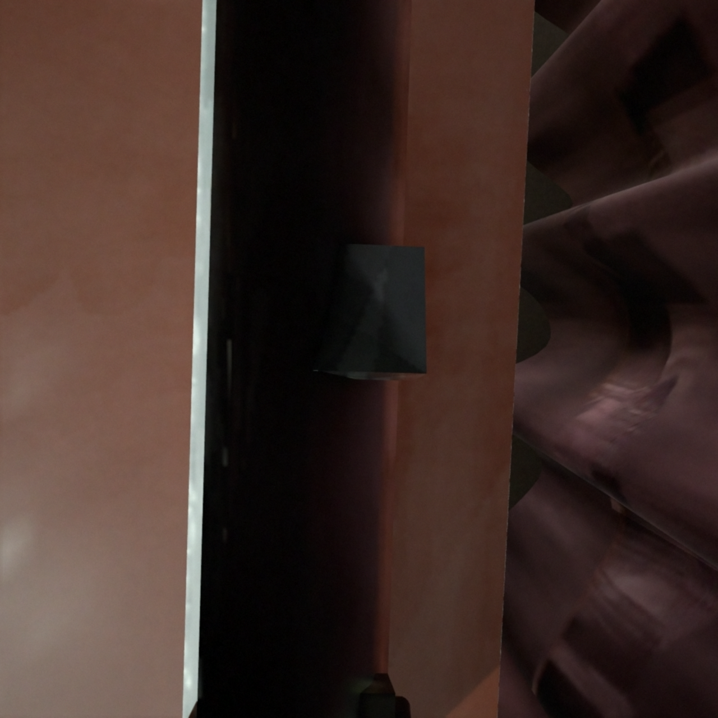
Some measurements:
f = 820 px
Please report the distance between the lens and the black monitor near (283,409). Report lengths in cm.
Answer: Around 10 cm
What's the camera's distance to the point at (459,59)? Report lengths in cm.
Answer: Around 44 cm
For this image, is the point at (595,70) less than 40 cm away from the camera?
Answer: No
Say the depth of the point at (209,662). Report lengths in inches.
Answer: Around 4 in
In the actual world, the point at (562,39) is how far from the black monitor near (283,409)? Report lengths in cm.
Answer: Around 92 cm
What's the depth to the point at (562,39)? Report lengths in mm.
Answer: Around 910 mm
